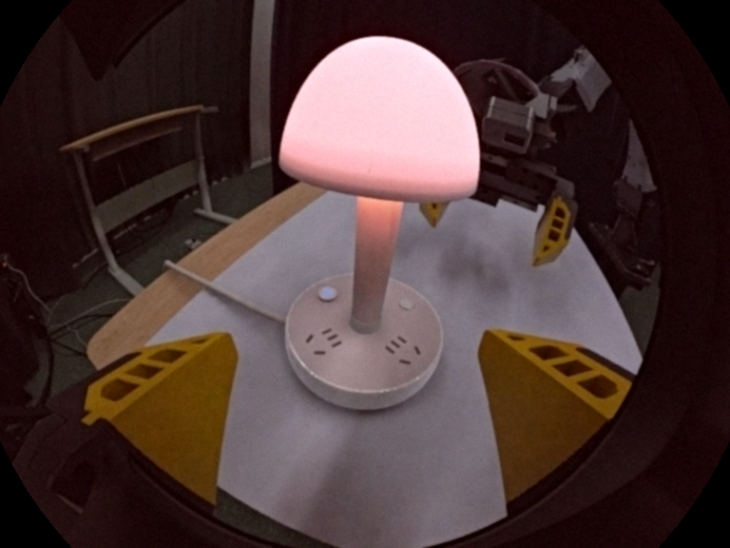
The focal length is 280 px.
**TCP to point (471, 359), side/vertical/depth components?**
Right 93 mm / down 93 mm / forward 72 mm.

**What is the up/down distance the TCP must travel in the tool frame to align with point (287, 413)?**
Down 88 mm.

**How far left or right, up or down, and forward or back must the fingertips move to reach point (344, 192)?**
Left 3 mm / up 50 mm / forward 18 mm.

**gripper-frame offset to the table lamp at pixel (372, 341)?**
Right 10 mm / down 59 mm / forward 64 mm.

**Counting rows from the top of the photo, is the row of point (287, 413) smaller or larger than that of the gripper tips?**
Larger.

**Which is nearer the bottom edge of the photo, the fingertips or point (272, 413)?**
Point (272, 413).

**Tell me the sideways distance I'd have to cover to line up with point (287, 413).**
Left 47 mm.

